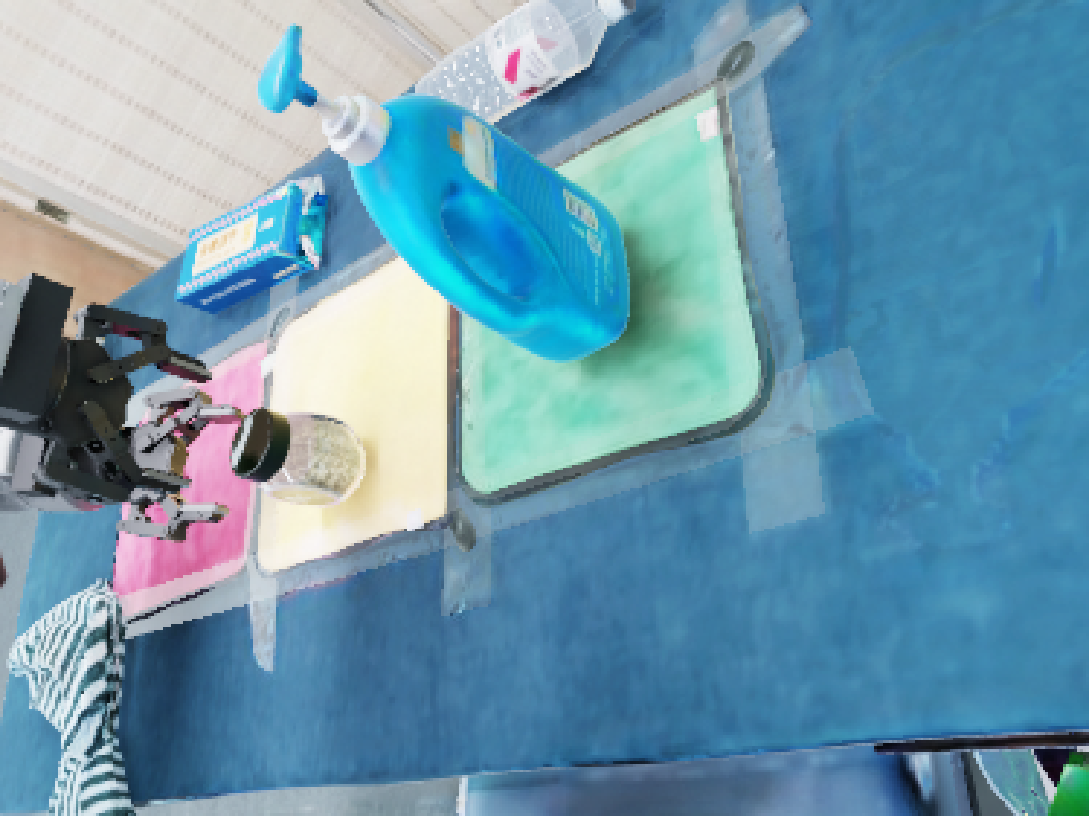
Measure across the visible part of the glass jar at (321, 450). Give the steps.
True size ≈ 8.9 cm
Edge pixels: (304, 505), (333, 415)
Size in pixels = √((333 − 304)² + (505 − 415)²) = 95 px
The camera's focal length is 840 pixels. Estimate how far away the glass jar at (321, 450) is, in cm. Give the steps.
Distance from the camera = focal length × true size / size in pixels = 840 × 8.9 / 95 = 78.7 cm
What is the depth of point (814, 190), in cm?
57.5
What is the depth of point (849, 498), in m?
0.501
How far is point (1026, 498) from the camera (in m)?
0.443
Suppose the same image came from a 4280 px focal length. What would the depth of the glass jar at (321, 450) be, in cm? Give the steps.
Distance from the camera = focal length × true size / size in pixels = 4280 × 8.9 / 95 = 401.0 cm
